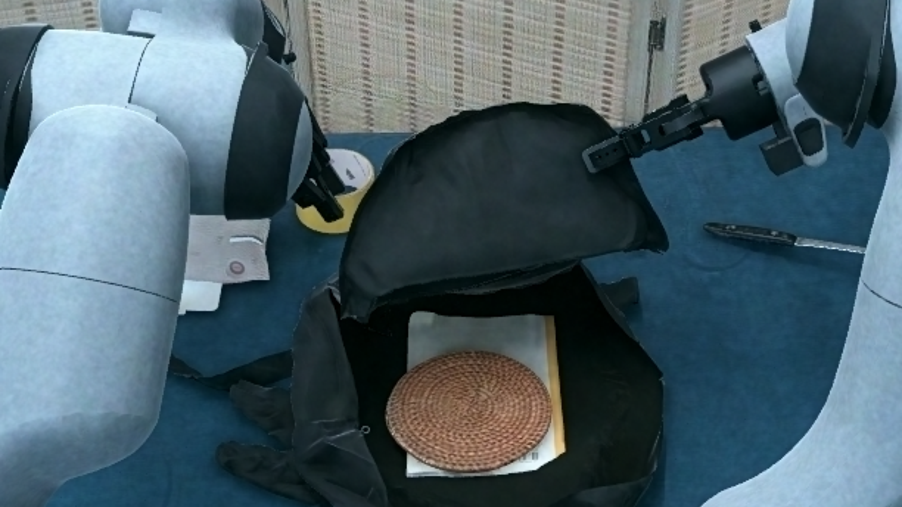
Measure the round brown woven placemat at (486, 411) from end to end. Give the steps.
True size ≈ 15.4 cm
Edge pixels: (386, 411), (550, 411)
Size in pixels = 550 − 386 = 164 px
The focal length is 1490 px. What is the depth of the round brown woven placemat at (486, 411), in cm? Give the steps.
Distance = focal length × true size ÷ size in pixels = 1490 × 15.4 ÷ 164 = 139.9 cm
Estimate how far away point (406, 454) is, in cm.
137.6
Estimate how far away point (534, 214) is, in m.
1.331
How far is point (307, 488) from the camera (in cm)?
133.4
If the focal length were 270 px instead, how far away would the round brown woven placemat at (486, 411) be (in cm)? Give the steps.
Distance = focal length × true size ÷ size in pixels = 270 × 15.4 ÷ 164 = 25.4 cm
